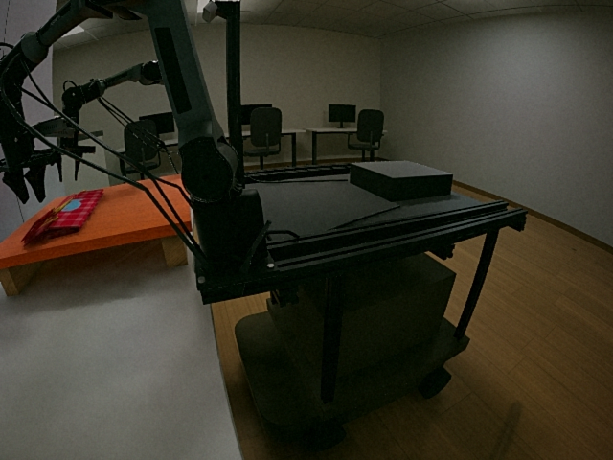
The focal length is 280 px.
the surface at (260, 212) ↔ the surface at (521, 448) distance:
1.25 metres.
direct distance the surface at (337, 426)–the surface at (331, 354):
0.35 metres.
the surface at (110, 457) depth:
0.15 metres.
